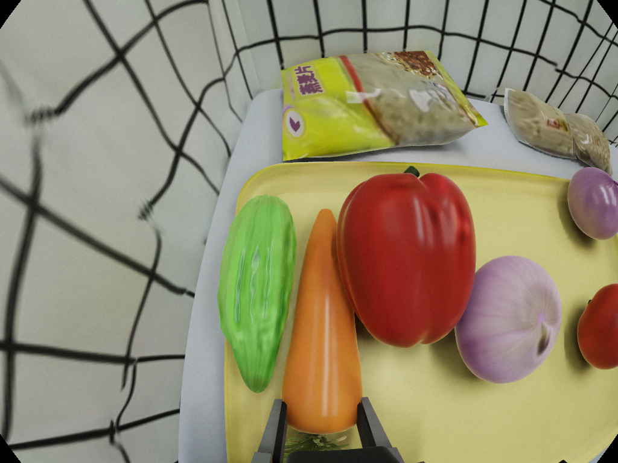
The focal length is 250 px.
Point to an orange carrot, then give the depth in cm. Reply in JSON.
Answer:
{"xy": [322, 377], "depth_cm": 11.3}

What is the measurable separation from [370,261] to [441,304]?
40mm

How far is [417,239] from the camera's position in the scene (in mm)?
101

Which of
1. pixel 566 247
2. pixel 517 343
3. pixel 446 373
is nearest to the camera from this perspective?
pixel 517 343

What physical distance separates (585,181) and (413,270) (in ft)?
0.778

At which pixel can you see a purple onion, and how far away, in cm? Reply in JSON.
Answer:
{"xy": [503, 322], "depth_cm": 9.7}

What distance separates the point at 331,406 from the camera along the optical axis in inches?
4.12

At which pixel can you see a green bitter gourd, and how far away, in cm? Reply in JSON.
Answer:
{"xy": [254, 343], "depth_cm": 12.3}

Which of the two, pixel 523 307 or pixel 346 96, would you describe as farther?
pixel 346 96

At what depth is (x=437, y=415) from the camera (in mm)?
127

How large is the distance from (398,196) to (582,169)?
0.252 m

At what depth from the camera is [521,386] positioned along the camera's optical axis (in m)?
0.121

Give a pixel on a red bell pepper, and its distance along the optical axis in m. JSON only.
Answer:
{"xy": [418, 247], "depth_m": 0.101}

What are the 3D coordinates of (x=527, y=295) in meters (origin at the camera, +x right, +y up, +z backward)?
(0.114, -0.033, -0.095)

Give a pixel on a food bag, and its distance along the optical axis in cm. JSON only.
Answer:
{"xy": [343, 88], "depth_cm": 19.7}

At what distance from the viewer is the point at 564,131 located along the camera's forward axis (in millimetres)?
189

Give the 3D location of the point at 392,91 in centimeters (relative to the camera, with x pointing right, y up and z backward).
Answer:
(7.4, 12.3, -19.3)

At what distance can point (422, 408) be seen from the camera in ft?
0.430

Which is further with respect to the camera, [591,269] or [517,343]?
[591,269]

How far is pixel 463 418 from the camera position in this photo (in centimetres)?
12.1

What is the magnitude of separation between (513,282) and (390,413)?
0.113 meters

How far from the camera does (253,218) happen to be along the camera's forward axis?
15.1cm
